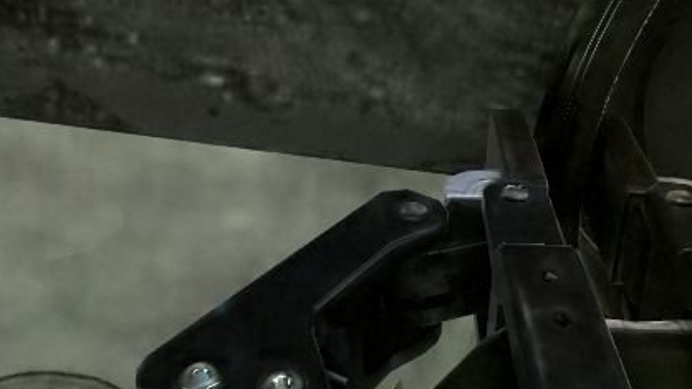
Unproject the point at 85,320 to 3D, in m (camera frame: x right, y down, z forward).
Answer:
(-0.129, 0.063, 0.388)

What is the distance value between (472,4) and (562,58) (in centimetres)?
5.2

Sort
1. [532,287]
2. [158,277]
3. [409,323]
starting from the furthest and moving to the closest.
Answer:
[158,277], [409,323], [532,287]

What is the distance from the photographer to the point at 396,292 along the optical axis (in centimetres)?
12.8

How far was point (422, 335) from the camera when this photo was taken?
0.426ft

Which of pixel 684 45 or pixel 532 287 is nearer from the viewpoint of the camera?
pixel 532 287

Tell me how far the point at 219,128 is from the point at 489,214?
0.302ft

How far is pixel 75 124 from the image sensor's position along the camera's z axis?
7.28 inches

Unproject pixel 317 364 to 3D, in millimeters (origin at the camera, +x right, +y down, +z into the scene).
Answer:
(-3, 20, 91)

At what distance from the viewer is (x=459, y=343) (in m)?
0.445

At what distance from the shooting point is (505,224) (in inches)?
4.64

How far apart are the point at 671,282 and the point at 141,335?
333 mm

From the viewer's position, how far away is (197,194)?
1.198 feet

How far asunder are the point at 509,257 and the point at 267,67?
4.01 inches

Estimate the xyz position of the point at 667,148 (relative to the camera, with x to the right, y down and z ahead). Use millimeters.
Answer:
(92, -13, 207)

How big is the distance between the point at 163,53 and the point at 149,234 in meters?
0.204

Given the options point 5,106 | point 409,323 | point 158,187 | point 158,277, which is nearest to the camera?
point 409,323

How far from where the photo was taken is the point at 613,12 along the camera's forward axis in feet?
0.445

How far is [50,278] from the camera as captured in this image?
373mm

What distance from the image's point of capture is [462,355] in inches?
17.70

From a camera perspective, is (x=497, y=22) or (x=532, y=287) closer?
(x=532, y=287)

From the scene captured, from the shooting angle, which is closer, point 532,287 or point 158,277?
point 532,287

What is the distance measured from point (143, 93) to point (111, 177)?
179 mm
